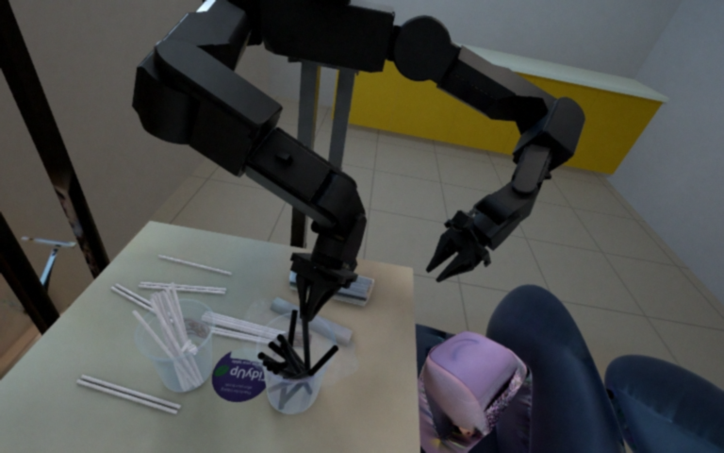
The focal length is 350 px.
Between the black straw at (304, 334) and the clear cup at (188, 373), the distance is 237 mm.
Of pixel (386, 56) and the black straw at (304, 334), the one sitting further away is pixel (386, 56).
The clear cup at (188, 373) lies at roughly 642 mm from the camera.
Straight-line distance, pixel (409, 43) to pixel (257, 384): 759 mm.
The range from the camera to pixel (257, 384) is 722 mm.
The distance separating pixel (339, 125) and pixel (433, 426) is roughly 794 mm.
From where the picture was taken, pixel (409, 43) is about 708 mm away.
